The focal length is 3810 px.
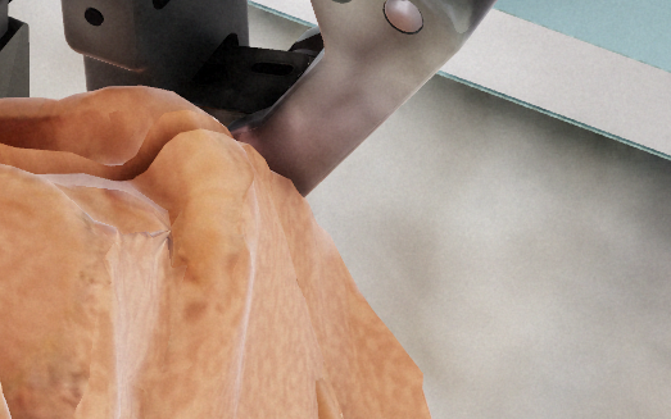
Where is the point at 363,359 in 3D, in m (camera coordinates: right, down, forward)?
(0.004, 0.021, 0.527)

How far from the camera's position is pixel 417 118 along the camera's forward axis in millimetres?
681

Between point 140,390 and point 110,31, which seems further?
point 110,31

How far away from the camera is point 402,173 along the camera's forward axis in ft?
2.209

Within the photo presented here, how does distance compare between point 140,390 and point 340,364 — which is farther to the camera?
point 340,364

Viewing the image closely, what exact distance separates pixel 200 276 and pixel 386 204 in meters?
0.188

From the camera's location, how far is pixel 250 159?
504 millimetres

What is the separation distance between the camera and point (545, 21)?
2.141 feet

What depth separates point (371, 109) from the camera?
0.500 m

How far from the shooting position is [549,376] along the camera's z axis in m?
0.651

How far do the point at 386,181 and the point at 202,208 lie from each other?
0.188 meters

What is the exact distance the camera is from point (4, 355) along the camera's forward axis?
448 millimetres

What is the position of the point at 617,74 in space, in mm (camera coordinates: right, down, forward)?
(48, -23, 651)

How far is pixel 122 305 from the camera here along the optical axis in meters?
0.460

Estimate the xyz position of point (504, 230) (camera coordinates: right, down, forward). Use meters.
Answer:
(0.030, 0.004, 0.668)

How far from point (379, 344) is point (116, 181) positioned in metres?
0.054

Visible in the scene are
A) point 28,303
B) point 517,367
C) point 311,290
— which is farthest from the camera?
point 517,367

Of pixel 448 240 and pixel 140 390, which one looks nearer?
pixel 140 390

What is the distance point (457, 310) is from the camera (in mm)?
656

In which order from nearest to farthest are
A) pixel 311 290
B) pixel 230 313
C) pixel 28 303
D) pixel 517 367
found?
pixel 28 303 → pixel 230 313 → pixel 311 290 → pixel 517 367

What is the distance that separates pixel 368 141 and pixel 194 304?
0.198m

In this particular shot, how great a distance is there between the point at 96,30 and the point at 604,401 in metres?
0.169
